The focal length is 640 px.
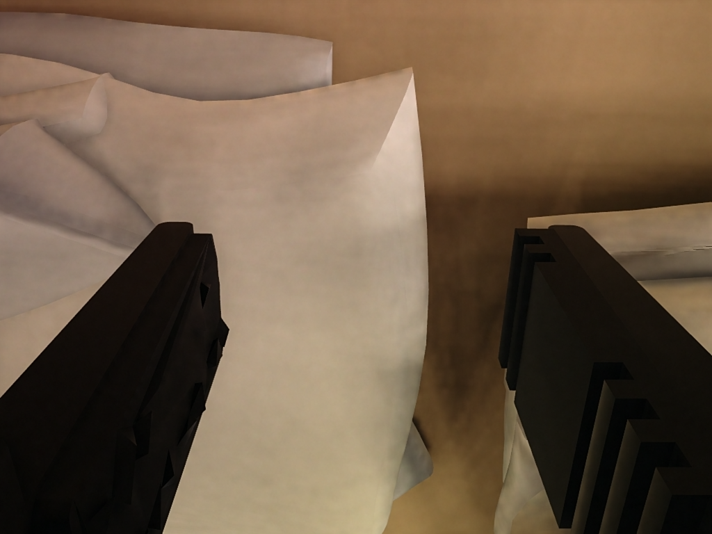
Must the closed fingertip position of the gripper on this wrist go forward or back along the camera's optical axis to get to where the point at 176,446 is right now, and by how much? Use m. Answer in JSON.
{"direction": "back", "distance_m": 0.017}

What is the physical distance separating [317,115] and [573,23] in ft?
0.211

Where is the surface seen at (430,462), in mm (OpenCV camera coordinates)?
(21, 55, 179)

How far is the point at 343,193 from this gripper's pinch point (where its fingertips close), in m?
0.012

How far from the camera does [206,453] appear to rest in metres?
0.110

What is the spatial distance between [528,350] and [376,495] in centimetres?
5.9

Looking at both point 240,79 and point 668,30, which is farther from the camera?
point 668,30

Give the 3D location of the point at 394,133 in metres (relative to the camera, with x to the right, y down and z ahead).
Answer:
(0.004, -0.015, 0.070)

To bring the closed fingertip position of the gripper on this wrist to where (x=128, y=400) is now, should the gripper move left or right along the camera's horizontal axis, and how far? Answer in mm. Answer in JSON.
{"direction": "left", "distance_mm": 16}

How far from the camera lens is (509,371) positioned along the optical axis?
6.7 cm

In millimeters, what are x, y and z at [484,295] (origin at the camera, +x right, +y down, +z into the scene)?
(31, 7, 151)

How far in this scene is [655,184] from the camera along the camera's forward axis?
13.2 centimetres

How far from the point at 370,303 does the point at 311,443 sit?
0.032m

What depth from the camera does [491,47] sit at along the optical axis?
0.115 metres

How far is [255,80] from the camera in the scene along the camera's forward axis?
0.083 m

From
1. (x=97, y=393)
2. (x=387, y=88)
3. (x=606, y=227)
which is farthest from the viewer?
(x=606, y=227)

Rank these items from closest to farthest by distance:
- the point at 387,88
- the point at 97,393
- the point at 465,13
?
the point at 97,393
the point at 387,88
the point at 465,13

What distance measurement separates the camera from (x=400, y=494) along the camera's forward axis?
175mm

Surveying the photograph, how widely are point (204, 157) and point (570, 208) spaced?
0.087 m

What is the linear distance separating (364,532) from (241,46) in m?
0.088

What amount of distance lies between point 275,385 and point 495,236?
0.066m

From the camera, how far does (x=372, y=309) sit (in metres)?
0.084

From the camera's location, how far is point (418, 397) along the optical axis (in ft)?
0.566

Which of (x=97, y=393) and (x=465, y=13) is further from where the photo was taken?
(x=465, y=13)

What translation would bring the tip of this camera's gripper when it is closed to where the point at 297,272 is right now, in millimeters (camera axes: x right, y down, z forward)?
(-9, -2, 14)

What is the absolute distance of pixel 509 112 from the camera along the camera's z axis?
0.123 metres

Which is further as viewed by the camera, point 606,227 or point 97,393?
point 606,227
